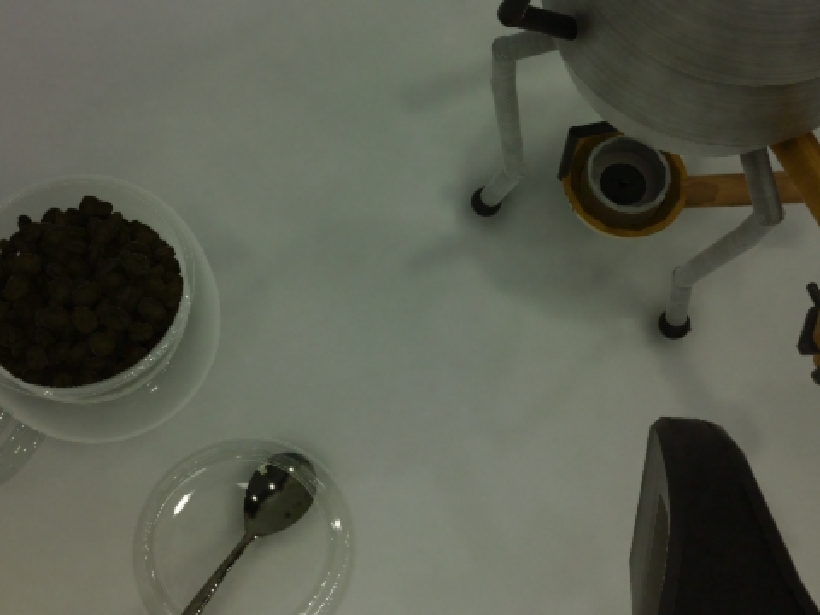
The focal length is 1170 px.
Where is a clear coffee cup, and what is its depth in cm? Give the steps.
Location: (84, 417)
Endpoints: (16, 189), (110, 442)
Size in pixels = sqrt((110 - 16)**2 + (442 - 189)**2) = 270 px
True size ~ 10.1 cm
Depth = focal length * true size / size in pixels = 1170 * 10.1 / 270 = 43.8 cm
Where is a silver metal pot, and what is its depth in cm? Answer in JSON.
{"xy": [771, 67], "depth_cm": 32.5}
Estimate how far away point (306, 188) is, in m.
0.532
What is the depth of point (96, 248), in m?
0.438
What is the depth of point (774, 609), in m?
0.082
